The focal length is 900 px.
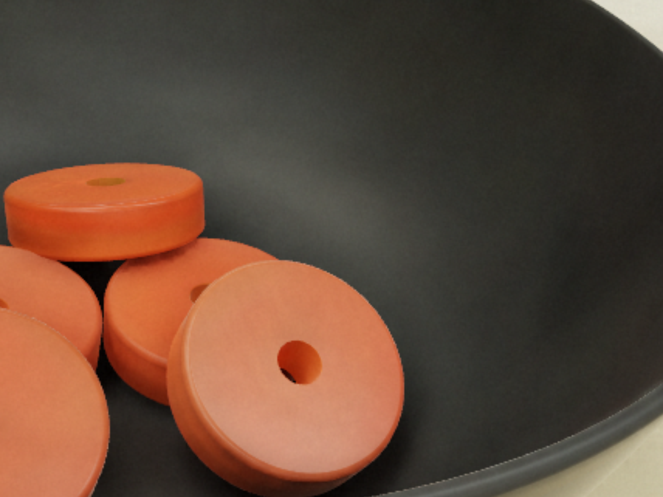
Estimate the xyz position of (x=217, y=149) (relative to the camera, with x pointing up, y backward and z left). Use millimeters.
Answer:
(23, -205, 26)

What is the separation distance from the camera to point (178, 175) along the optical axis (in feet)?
0.577

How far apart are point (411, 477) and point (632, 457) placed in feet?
0.164

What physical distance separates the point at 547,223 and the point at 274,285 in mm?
54

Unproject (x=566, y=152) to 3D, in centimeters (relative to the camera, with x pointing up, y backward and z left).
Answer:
(1.8, -16.4, -4.3)

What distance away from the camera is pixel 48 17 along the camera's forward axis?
0.196m

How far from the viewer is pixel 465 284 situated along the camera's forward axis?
174 millimetres

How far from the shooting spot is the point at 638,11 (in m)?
0.389

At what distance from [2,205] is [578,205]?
0.114 meters

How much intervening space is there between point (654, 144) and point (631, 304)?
1.08 inches

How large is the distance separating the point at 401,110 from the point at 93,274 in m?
0.073

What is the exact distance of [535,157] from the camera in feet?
0.561

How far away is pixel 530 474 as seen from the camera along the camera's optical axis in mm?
67

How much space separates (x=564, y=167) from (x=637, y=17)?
0.817ft

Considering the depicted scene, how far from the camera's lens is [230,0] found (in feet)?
0.661

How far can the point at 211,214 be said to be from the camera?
0.646 feet

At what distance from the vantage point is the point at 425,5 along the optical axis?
0.616 feet

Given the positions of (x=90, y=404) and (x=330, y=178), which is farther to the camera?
(x=330, y=178)

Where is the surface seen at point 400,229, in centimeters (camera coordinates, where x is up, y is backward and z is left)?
(0.4, -18.9, -1.4)
